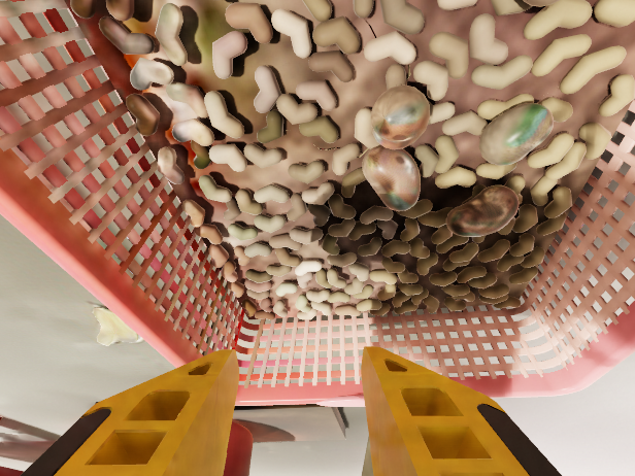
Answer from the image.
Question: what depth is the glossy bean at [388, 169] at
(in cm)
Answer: Its depth is about 13.4 cm.

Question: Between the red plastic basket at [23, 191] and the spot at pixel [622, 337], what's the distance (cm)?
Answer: 26.6 cm

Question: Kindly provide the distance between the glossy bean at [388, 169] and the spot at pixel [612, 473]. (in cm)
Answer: About 132.5 cm, straight-line.

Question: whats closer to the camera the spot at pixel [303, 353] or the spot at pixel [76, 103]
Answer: The spot at pixel [76, 103] is the nearer one.

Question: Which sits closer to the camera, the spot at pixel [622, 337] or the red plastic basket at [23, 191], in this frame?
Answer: I'd say the red plastic basket at [23, 191].

